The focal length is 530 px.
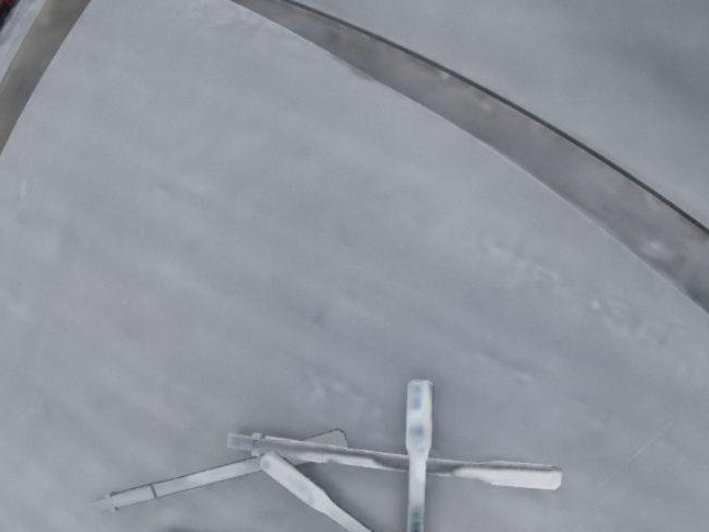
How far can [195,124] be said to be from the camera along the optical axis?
173mm

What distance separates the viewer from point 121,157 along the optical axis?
178 mm

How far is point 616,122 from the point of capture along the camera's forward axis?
14.7 centimetres

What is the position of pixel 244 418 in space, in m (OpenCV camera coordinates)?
(-0.036, 0.047, 0.160)

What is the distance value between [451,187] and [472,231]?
0.050 feet

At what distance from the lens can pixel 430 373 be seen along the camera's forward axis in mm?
151

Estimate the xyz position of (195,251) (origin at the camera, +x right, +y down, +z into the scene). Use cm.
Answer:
(-5.2, -0.6, 16.8)

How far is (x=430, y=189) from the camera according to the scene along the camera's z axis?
0.16 m

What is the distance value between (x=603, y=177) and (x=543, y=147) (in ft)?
0.07

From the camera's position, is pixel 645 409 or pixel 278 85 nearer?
pixel 645 409

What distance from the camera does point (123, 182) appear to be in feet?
0.58

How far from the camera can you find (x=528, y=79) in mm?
153

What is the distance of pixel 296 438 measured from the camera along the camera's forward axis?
15.7cm

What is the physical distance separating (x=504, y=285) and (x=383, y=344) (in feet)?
0.13

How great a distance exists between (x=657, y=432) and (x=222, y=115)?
17.5cm

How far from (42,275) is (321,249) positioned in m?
0.11

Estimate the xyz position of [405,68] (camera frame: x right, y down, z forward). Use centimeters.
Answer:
(1.5, -6.5, 16.4)

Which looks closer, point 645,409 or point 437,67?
point 645,409

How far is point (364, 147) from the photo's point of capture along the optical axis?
0.16m

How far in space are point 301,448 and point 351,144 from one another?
0.307 feet

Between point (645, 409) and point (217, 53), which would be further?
point (217, 53)
